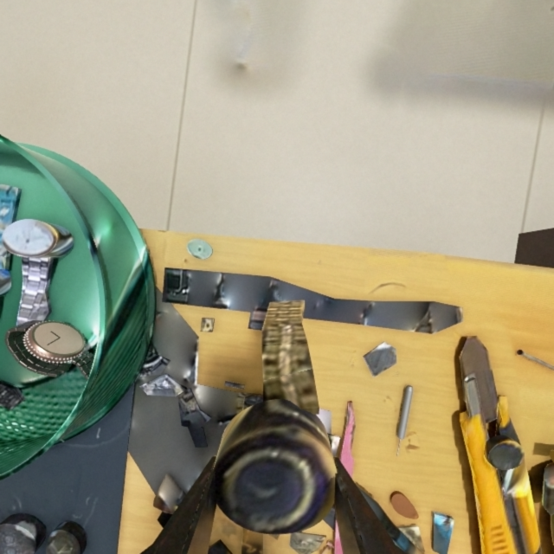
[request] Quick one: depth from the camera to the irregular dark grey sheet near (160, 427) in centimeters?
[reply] 22.5
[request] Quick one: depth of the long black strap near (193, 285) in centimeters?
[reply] 21.8
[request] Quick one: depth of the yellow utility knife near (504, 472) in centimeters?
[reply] 20.4
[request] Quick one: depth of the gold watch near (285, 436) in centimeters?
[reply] 6.9
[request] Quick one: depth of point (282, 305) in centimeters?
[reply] 13.9
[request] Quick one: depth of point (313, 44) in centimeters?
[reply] 45.4
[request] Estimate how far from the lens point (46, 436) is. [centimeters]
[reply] 22.1
